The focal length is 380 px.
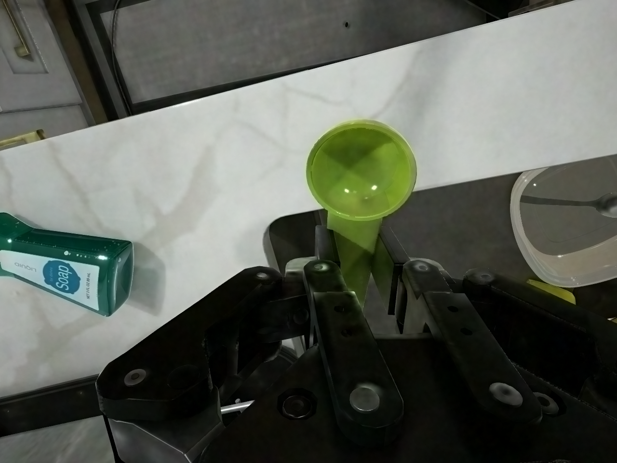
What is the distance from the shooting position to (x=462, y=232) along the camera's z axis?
48.3 cm

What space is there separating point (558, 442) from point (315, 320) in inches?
2.09

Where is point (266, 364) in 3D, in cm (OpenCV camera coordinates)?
(-3.3, 10.3, 29.4)

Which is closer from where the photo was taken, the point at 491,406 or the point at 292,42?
the point at 491,406

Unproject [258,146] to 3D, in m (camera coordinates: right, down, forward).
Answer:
(-0.032, -0.053, 0.238)

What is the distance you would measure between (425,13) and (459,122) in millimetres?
958

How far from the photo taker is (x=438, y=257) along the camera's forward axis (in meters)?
0.500

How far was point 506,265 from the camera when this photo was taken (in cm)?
49.4

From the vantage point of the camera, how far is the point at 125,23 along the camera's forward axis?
3.572 ft

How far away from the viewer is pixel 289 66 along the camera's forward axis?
108.4 cm

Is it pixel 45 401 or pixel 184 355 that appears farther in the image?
pixel 45 401

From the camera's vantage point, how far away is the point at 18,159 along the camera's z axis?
25.9 centimetres

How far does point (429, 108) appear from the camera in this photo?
219mm

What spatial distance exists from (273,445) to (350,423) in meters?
0.014

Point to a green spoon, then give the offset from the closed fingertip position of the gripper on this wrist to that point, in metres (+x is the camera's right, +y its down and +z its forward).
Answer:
(347,179), offset (-0.002, -0.030, -0.010)

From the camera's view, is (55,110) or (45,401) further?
(55,110)

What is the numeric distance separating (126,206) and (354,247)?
0.589 feet

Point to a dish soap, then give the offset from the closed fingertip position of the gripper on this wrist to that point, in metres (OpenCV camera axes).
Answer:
[68,271], offset (-0.177, 0.018, 0.081)

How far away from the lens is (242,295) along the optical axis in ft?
0.346

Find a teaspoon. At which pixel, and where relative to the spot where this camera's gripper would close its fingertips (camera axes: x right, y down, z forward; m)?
[610, 208], offset (0.337, -0.036, 0.278)
